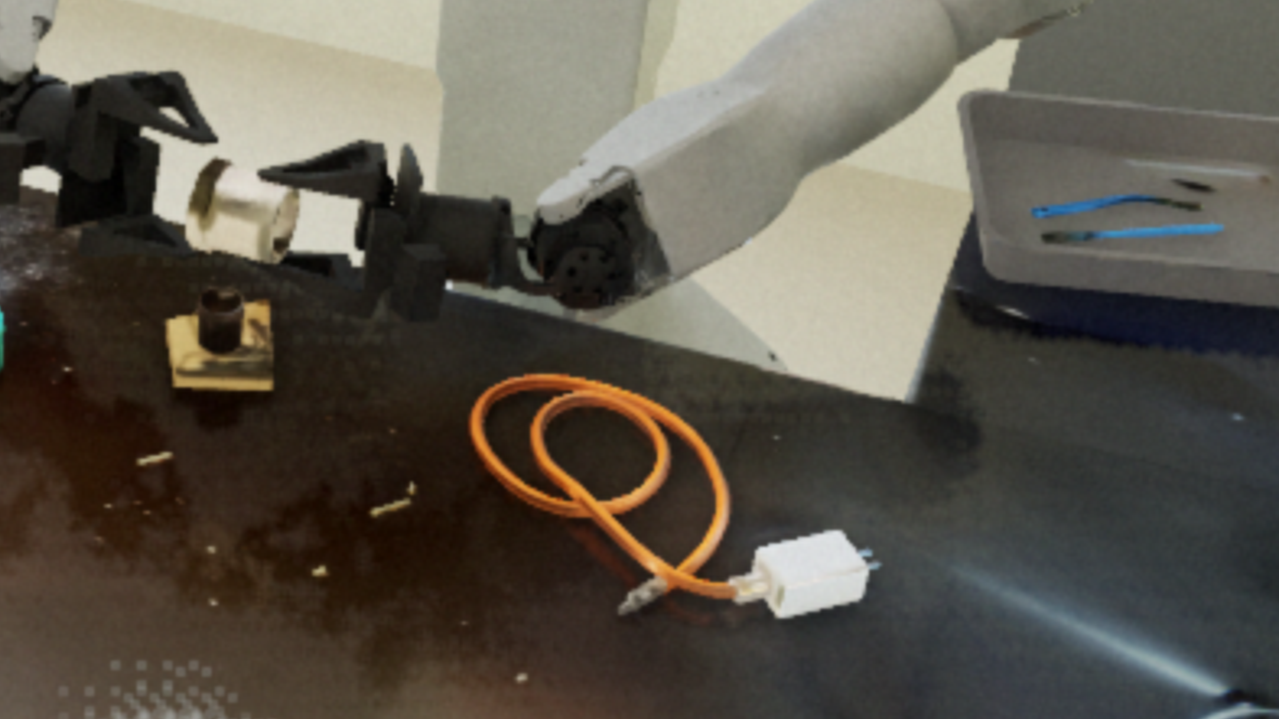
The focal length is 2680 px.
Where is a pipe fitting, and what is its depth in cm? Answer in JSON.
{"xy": [261, 222], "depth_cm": 171.2}
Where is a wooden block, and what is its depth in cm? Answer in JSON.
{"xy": [219, 372], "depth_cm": 183.7}
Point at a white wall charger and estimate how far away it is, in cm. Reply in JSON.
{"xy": [844, 574], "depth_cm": 170.2}
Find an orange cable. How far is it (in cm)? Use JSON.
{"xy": [759, 587], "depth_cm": 169.9}
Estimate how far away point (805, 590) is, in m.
1.694
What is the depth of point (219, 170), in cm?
172.9
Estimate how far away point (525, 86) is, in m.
2.367
